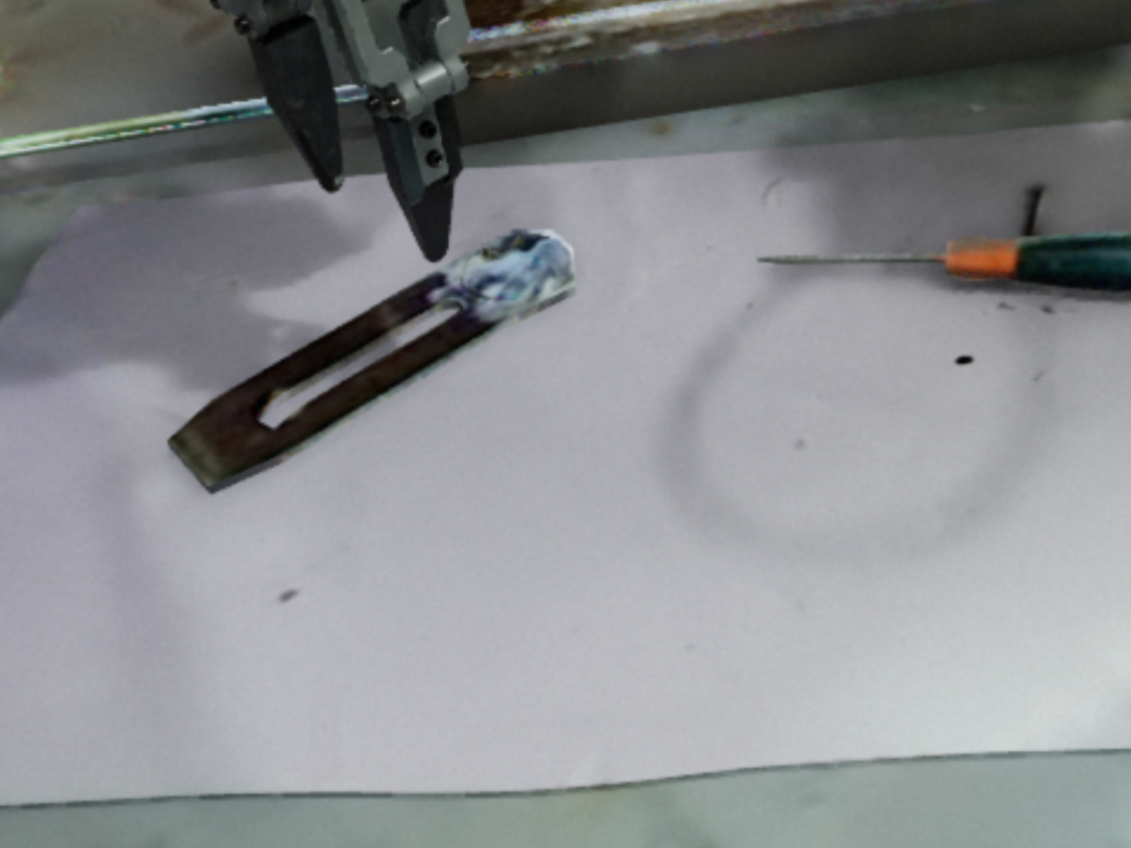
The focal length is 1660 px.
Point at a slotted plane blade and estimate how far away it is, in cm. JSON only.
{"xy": [525, 261], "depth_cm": 59.3}
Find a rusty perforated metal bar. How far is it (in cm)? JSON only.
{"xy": [801, 31], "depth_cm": 64.3}
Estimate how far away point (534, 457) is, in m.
0.539
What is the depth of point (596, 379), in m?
0.561
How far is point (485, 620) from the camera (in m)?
0.495
